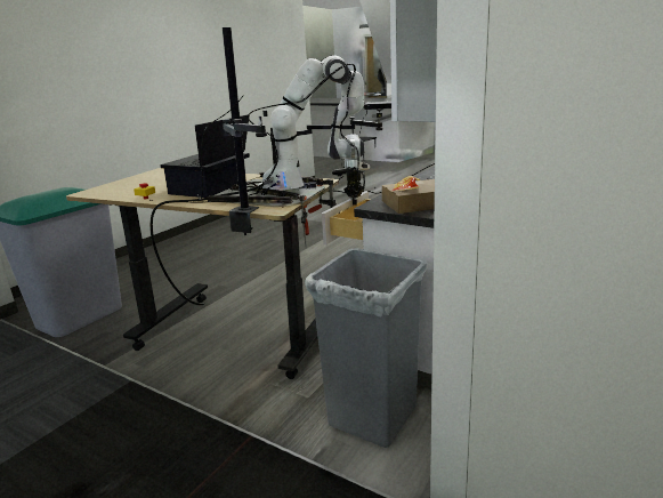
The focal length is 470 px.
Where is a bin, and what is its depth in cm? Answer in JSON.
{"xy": [41, 232], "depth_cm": 258.0}
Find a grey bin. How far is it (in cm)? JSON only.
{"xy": [389, 344], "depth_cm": 172.7}
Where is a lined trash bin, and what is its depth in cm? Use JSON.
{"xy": [346, 278], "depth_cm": 202.8}
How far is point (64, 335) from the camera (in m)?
2.801
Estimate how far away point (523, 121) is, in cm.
106.2
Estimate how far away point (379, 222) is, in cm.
208.6
